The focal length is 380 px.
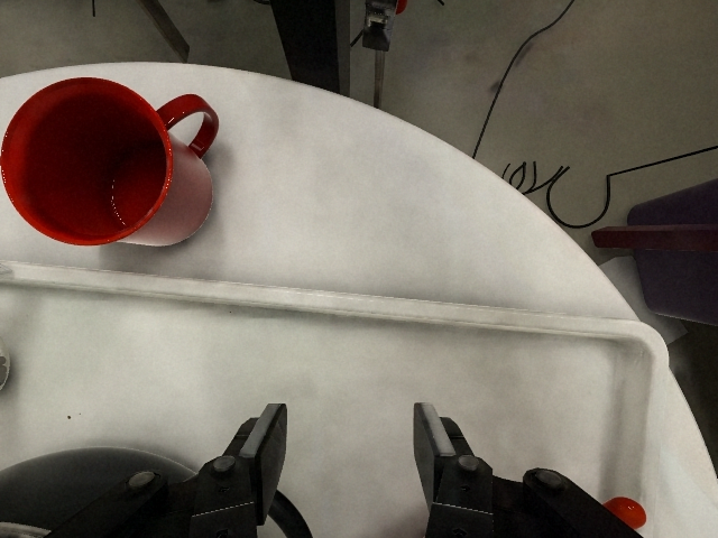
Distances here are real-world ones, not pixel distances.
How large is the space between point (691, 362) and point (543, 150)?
72.5cm

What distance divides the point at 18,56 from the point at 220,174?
1.208 meters

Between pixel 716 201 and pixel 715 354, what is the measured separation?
54.1 cm

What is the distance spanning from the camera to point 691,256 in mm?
873

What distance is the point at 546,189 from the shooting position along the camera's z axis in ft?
3.479

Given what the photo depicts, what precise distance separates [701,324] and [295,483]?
128.0cm

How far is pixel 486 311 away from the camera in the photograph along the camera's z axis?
0.853ft

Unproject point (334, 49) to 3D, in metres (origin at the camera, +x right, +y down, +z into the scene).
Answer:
(-0.031, -0.284, 0.491)

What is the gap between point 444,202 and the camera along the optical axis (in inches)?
11.48

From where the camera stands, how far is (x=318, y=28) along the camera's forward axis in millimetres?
457

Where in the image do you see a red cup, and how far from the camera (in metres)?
(125, 169), 0.284 metres

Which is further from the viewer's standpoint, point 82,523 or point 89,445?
point 89,445

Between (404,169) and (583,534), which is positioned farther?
(404,169)

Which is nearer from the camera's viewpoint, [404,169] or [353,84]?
[404,169]

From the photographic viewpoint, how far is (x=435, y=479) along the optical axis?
0.107 metres

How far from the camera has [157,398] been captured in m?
0.279

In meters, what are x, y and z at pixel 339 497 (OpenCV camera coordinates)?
(-0.015, 0.170, 0.282)

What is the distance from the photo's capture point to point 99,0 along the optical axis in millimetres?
1033
